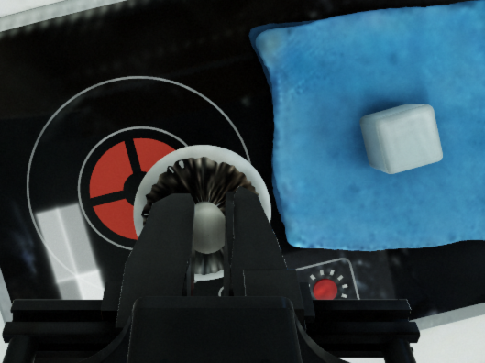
1. In which direction and by how much should the end effector translate sideways to align with the block? In m, please. Digits only. Positive means right.
0.08
2. would 0.03 metres of forward travel leave the gripper short of the block
yep
